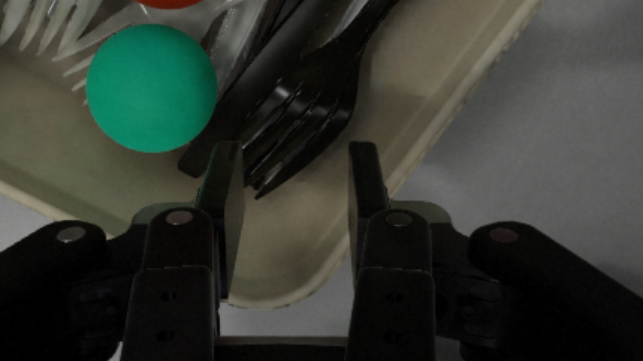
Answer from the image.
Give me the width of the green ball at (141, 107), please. 1.5 inches
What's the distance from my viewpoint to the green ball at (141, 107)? 7.9 inches
